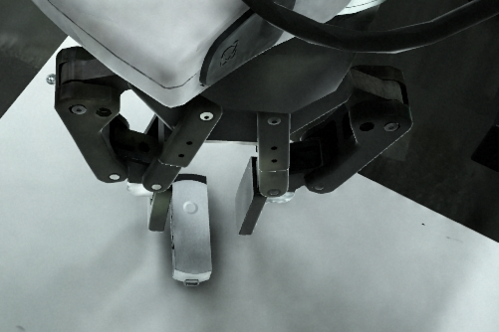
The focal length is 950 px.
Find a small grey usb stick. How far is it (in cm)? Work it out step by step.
Pixel: (191, 206)
Edge pixels: (171, 230), (209, 229)
Span in the image = sqrt((209 - 171)^2 + (230 - 229)^2) = 38 px
Real span ≈ 1.8 cm
Depth = focal length * real span / span in the image = 950 * 1.8 / 38 = 45.0 cm
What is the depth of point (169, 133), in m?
0.376
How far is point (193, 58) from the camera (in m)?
0.226
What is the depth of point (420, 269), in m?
0.455
